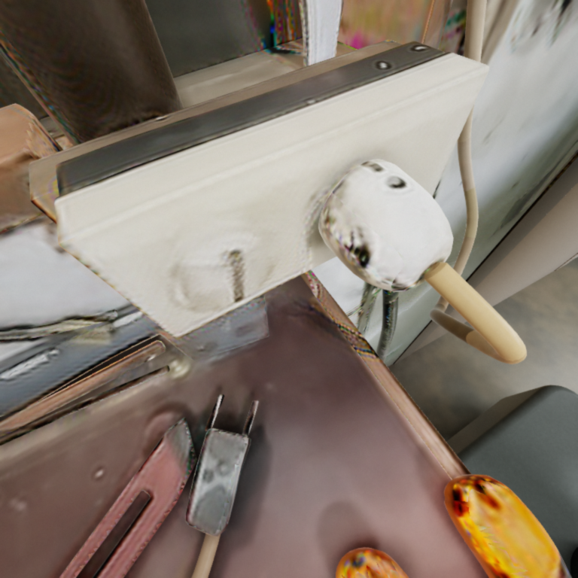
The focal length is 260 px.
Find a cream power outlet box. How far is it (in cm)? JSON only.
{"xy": [144, 199], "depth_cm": 6.3}
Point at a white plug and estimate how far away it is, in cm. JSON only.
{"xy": [391, 257], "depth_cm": 7.2}
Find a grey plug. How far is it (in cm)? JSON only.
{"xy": [214, 466], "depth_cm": 12.1}
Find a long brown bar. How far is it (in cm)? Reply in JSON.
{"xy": [155, 347], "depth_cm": 16.3}
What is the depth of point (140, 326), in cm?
15.3
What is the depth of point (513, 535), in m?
0.09
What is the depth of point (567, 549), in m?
0.52
